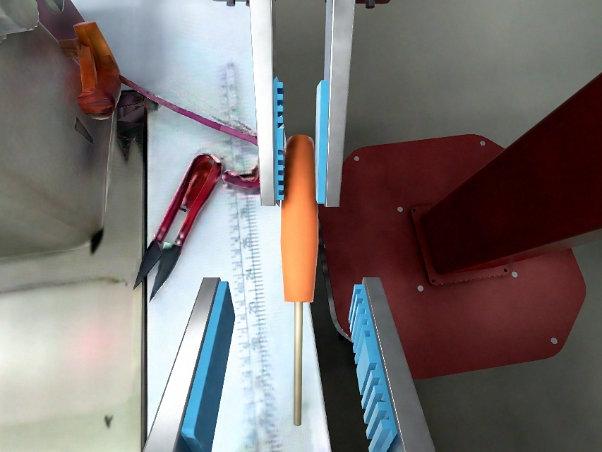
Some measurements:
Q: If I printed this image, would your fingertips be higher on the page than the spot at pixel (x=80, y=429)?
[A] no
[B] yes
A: B
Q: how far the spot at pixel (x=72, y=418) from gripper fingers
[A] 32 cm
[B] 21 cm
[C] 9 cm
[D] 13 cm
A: B
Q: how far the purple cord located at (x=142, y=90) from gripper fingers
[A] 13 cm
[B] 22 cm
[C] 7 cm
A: B
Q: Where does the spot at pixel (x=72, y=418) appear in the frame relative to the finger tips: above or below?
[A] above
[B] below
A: B
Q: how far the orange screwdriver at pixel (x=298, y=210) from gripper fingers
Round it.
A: 4 cm
